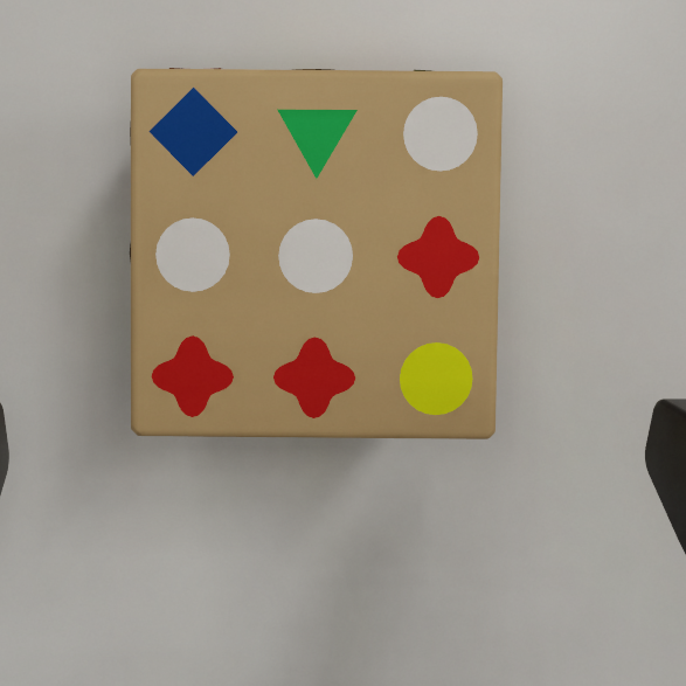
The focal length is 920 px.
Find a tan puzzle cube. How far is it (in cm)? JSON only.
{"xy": [368, 249], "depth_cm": 13.8}
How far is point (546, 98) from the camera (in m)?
0.192
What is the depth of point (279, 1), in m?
0.191
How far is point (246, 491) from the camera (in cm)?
19.6
